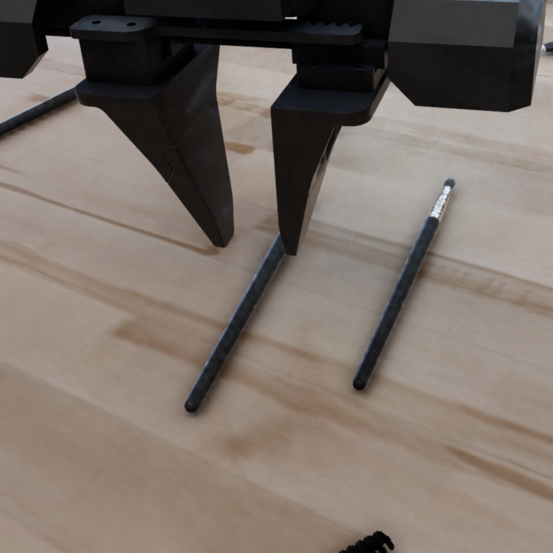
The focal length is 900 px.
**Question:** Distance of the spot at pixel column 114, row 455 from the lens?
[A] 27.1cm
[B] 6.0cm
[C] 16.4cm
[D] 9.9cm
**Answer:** A

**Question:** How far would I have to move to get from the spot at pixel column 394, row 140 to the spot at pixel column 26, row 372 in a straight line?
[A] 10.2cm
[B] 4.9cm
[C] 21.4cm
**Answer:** C

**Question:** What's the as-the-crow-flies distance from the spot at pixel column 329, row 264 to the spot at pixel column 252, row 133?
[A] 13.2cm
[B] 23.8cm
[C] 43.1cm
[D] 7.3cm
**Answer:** A

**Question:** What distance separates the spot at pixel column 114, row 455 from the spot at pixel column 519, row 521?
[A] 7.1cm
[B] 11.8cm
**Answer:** B

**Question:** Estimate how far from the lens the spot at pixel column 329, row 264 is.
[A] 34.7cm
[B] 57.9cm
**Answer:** A

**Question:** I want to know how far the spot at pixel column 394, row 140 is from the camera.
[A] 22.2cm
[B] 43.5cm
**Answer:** B

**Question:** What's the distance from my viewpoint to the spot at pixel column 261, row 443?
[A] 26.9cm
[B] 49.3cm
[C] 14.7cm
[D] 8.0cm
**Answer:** A

